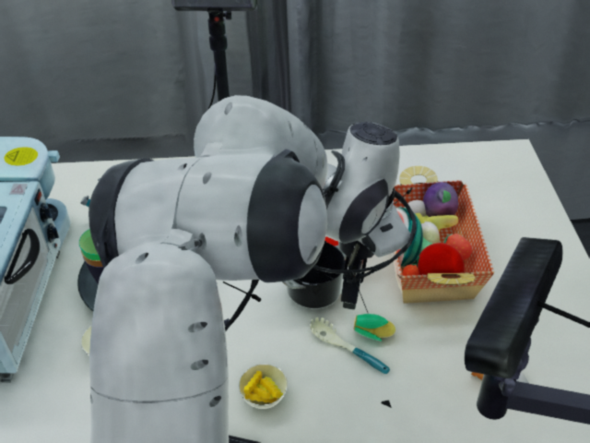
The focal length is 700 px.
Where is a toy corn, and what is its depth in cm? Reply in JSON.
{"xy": [374, 331], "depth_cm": 127.6}
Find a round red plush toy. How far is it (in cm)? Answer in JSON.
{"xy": [447, 263], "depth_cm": 128.7}
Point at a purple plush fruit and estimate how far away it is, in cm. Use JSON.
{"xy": [444, 203], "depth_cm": 141.2}
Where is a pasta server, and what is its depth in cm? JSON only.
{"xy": [318, 326], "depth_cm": 131.3}
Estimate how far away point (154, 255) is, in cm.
53.7
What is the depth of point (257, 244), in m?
0.56
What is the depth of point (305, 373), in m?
1.25
